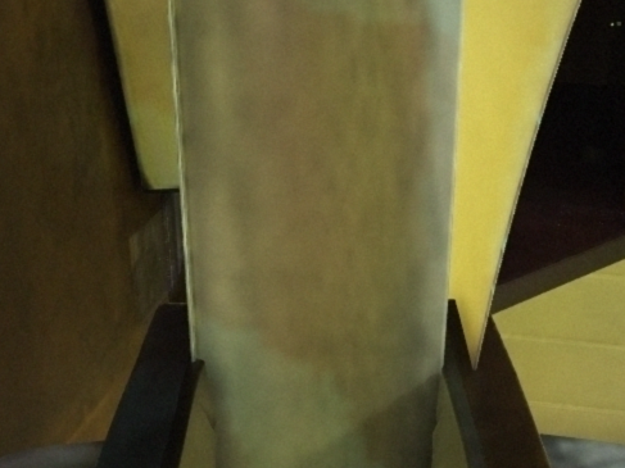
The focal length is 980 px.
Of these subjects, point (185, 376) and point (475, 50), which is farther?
point (475, 50)

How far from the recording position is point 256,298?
91mm

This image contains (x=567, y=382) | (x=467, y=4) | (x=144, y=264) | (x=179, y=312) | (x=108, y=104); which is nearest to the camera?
(x=179, y=312)

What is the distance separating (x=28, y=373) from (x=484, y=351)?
0.894 feet

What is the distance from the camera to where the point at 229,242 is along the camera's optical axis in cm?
8.8

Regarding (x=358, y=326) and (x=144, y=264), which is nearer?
(x=358, y=326)

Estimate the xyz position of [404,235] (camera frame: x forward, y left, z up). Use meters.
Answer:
(0.087, -0.008, 0.000)

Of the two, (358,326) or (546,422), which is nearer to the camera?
(358,326)

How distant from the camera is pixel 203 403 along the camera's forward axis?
0.298 ft

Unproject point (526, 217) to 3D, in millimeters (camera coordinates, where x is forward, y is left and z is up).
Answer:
(633, -139, 11)

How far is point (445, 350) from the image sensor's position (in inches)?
3.77

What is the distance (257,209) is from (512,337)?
0.986 m

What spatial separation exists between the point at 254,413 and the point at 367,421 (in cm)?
1.1

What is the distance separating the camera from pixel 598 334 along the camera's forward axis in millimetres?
1019

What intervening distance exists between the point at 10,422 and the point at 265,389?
264 millimetres

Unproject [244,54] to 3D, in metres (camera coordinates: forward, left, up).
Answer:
(0.081, 0.006, 0.015)

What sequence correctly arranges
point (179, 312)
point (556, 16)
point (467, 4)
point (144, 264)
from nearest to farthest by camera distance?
1. point (556, 16)
2. point (179, 312)
3. point (467, 4)
4. point (144, 264)

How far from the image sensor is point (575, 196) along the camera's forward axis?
659 mm

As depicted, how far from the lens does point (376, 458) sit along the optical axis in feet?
0.320

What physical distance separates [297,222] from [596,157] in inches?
26.20

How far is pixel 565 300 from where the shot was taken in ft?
3.305

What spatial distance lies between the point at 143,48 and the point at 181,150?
0.271 meters

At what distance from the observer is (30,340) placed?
33.7 centimetres
